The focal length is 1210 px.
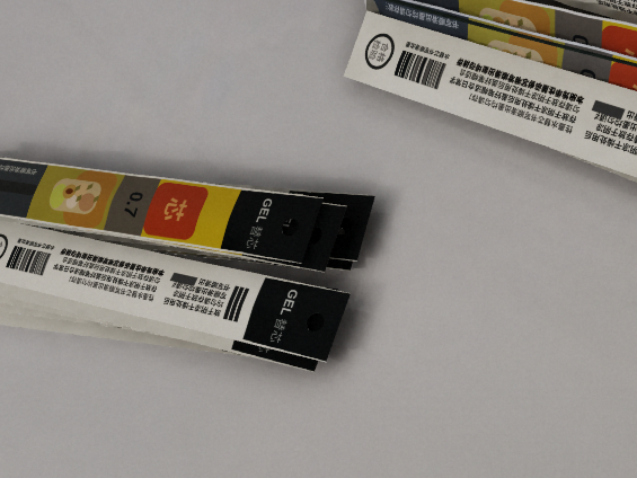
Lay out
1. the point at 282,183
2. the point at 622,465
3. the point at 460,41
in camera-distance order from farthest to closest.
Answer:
the point at 282,183 > the point at 460,41 > the point at 622,465

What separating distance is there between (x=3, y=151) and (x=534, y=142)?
24.1 centimetres

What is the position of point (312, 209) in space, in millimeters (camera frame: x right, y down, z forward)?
(-2, -11, 438)

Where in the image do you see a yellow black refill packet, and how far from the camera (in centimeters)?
(129, 210), 47.1 centimeters

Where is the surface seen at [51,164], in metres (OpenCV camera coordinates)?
(-0.110, -0.031, 0.499)

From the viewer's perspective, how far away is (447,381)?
406mm

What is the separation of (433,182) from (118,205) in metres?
0.124

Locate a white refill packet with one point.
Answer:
(21,246)

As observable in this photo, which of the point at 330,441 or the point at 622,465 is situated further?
the point at 330,441

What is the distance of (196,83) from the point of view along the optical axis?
1.665 feet

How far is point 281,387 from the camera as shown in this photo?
0.431 meters

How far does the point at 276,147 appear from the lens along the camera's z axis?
1.564ft

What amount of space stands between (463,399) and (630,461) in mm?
59

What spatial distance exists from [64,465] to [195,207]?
0.109 meters

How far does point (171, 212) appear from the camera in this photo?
0.461 metres

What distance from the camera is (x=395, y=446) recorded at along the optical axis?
0.404 metres

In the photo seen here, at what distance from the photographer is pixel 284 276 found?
0.450 m

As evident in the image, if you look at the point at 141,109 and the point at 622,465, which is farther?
the point at 141,109

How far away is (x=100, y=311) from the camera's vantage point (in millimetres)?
467
